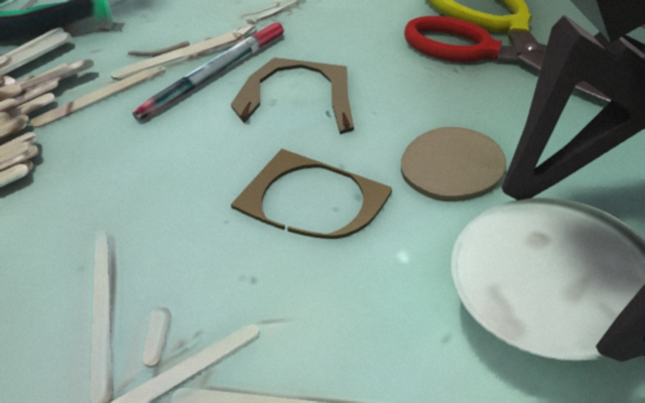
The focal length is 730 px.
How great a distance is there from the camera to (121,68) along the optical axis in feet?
1.571

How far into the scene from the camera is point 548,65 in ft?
0.989

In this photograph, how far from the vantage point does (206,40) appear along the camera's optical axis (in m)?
0.495

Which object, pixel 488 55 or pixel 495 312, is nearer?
pixel 495 312

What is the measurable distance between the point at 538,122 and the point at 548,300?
7.4 cm

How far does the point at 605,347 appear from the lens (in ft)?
0.859

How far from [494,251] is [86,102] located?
27.4cm

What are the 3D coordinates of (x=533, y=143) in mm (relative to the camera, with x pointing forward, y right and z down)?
(313, 90, -25)

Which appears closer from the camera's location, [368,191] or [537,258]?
[537,258]

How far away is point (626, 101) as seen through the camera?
310mm

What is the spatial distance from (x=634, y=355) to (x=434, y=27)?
0.280 meters

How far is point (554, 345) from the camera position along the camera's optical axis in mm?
277

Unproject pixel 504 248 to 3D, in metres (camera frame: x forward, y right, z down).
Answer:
(0.314, 0.078, 0.020)

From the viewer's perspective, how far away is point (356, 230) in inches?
14.40

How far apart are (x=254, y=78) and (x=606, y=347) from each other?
0.278 m

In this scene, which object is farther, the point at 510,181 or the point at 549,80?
the point at 510,181

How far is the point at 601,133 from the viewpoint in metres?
0.321

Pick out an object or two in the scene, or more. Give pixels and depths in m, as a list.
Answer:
- scissors [463,27]: 0.477 m
- marker [164,95]: 0.445 m
- craft stick [214,353]: 0.320 m
- curved brown cardboard offcut [252,88]: 0.454 m
- brown round disc [424,170]: 0.389 m
